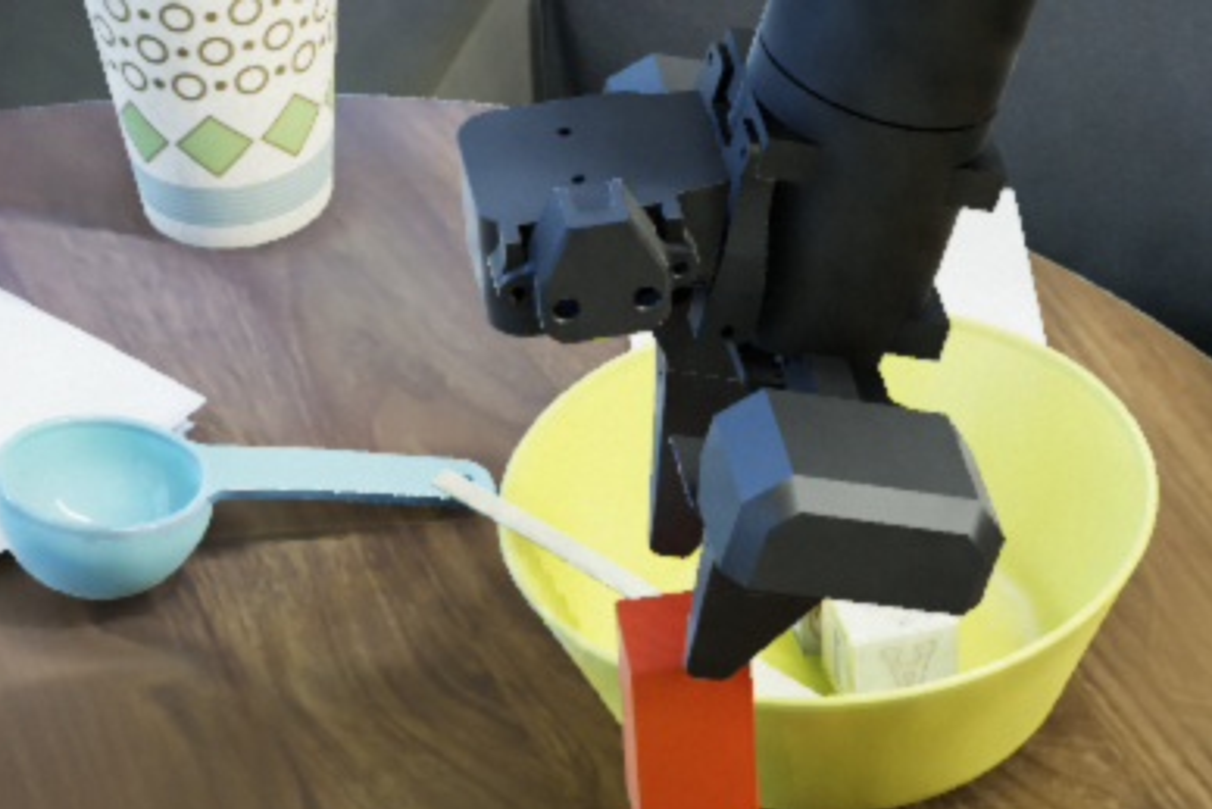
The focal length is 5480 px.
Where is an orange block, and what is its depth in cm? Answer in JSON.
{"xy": [682, 782], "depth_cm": 132.7}
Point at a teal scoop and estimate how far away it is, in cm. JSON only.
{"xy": [123, 488], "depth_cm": 155.5}
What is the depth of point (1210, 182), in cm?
262.7
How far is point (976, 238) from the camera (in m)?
1.645
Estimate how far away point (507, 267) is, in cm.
120.8
